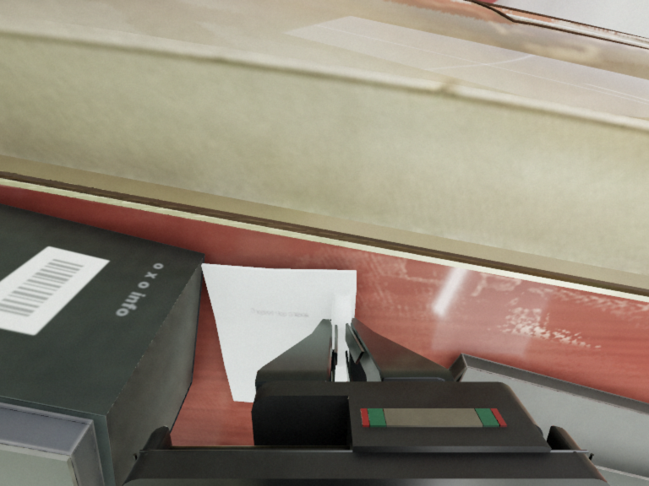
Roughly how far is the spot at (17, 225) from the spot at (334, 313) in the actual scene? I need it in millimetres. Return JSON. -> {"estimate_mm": 136}
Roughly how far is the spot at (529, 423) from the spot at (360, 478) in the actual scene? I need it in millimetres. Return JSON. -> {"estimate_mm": 42}
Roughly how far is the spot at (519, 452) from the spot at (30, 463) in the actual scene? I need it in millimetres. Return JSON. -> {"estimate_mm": 115}
